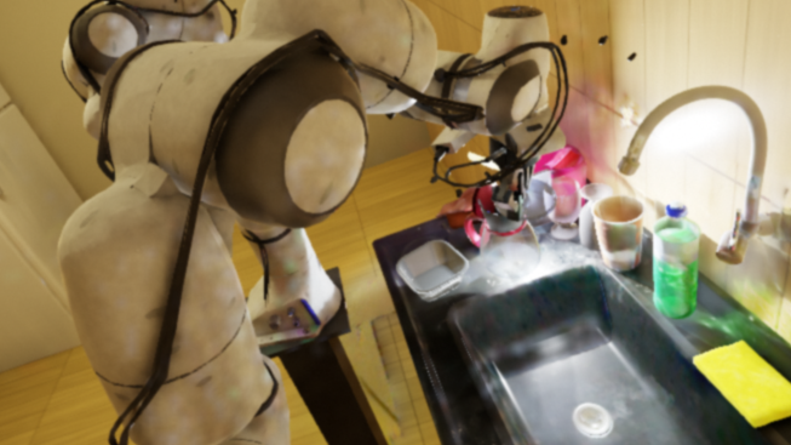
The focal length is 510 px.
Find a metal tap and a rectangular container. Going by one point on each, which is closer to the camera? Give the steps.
Metal tap: at (750, 226), depth ≈ 64.9 cm
Rectangular container: at (441, 273), depth ≈ 108.0 cm
Depths: 64.9 < 108.0
Answer: metal tap
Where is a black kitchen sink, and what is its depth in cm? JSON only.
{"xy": [580, 330], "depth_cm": 98.7}
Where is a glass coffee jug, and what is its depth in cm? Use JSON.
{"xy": [505, 262], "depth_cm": 98.8}
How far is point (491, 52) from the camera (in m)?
0.610
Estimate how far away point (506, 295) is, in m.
0.991
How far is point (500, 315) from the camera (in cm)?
99.9
